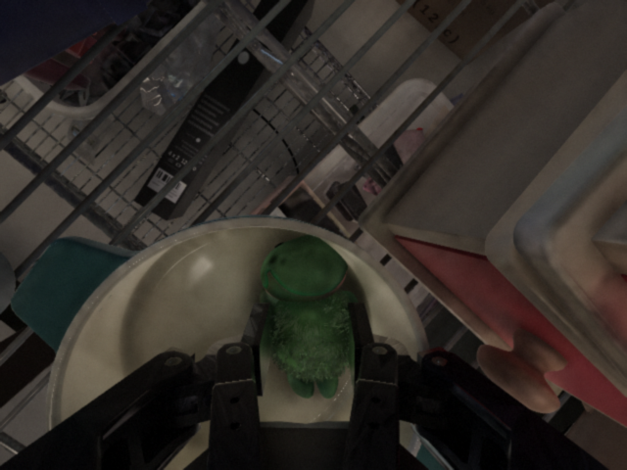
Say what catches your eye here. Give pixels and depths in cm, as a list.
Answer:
- green toy [298,300]: 15.8 cm

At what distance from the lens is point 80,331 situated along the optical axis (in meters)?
0.114

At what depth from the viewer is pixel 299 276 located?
15.1 cm

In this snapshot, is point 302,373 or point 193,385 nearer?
point 193,385

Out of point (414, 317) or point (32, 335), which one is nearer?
point (414, 317)

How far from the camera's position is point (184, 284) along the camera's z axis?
17.3 centimetres

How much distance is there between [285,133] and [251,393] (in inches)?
4.64

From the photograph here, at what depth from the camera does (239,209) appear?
874mm

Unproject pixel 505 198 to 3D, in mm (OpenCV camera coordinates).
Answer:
(55, -11, 108)

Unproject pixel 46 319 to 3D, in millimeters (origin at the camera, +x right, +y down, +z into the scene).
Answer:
(-80, 25, 113)

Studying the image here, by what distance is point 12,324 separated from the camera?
2.437ft

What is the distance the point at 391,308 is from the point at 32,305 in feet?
0.397

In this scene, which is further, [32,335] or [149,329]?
[32,335]

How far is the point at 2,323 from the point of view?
0.807m

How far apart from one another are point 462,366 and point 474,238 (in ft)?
0.137

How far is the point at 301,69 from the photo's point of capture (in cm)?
17.8

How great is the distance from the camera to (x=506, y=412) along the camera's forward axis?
9.8 centimetres
